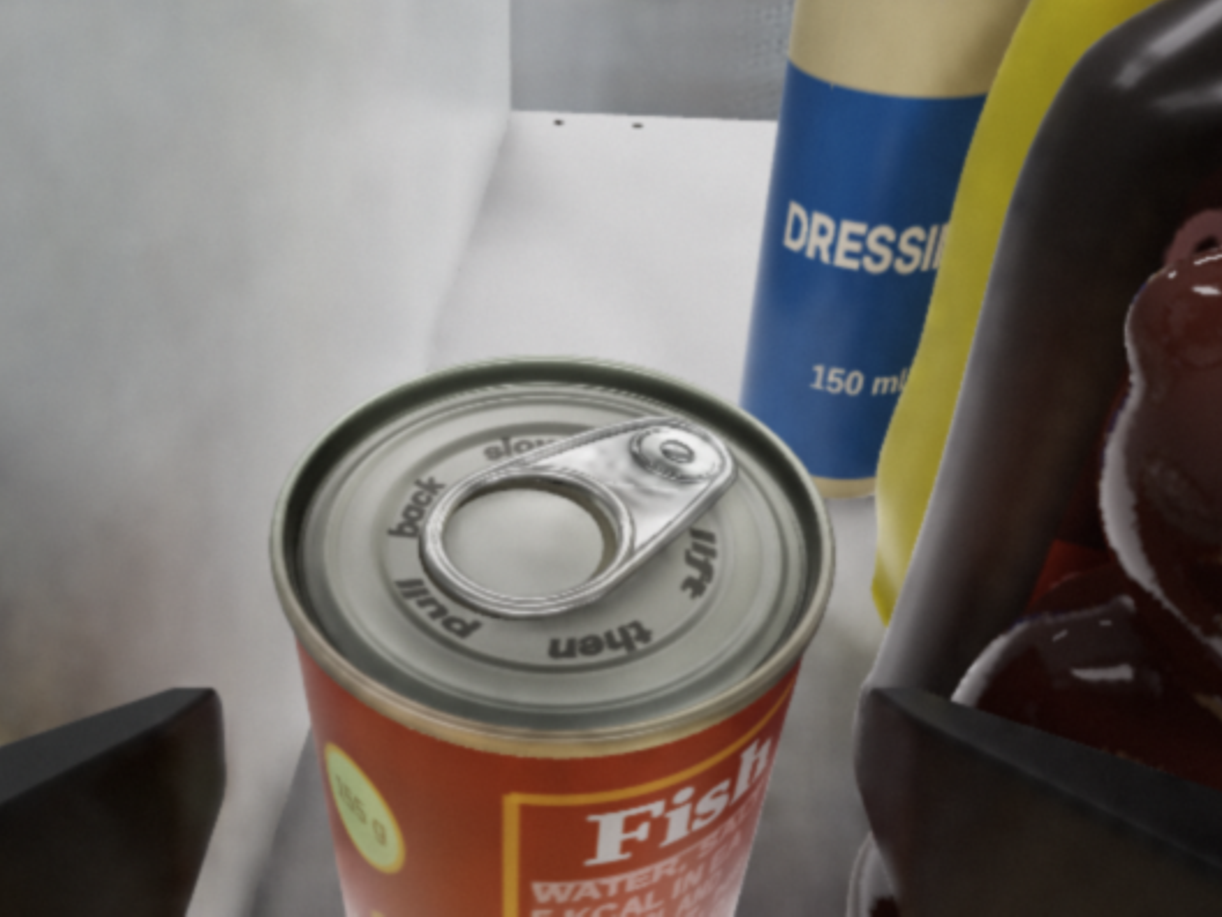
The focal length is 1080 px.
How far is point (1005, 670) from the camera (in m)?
0.107
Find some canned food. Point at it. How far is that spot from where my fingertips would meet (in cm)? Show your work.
Where the fingertips would meet: pixel (543, 747), depth ≈ 9.9 cm
Canned food: pixel (572, 617), depth ≈ 10.0 cm
Ahead = object depth - fingertip depth = 10.0 - 9.9 = 0.1 cm
Right of the fingertips ≈ 0.3 cm
Down from the fingertips ≈ -1.2 cm
Total distance = sqrt(ahead^2 + right^2 + down^2) = sqrt(0.1^2 + 0.3^2 + (-1.2)^2) = 1.2 cm
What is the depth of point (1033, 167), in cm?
11.9
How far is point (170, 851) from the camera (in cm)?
8.4
